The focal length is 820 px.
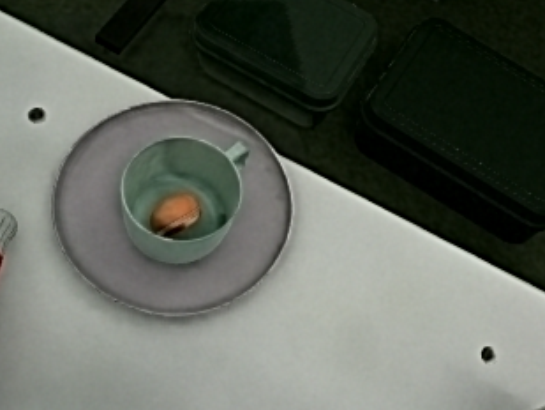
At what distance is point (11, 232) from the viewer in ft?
2.896

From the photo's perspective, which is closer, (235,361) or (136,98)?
(235,361)

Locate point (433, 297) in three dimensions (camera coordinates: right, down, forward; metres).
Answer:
(0.190, 0.109, 0.964)

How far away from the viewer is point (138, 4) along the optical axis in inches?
70.02

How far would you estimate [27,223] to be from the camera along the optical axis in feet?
3.049

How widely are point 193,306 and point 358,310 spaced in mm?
189

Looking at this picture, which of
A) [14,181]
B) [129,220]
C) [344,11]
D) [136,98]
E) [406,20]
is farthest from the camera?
[406,20]

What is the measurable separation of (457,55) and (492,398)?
95.2 cm

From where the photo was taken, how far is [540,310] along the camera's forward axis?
3.209 ft

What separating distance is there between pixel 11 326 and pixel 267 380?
0.891ft

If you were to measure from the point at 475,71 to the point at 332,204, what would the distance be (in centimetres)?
81.8

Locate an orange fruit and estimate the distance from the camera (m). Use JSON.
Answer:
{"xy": [179, 207], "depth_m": 0.891}

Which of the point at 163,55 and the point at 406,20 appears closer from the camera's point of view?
the point at 163,55

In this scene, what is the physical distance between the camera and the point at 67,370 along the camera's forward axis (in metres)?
0.865

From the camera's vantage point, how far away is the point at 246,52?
1.605m

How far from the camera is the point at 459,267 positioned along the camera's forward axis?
98.7cm

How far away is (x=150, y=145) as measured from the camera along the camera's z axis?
89.7 cm

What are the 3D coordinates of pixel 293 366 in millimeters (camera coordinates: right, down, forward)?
(24, 175, 901)
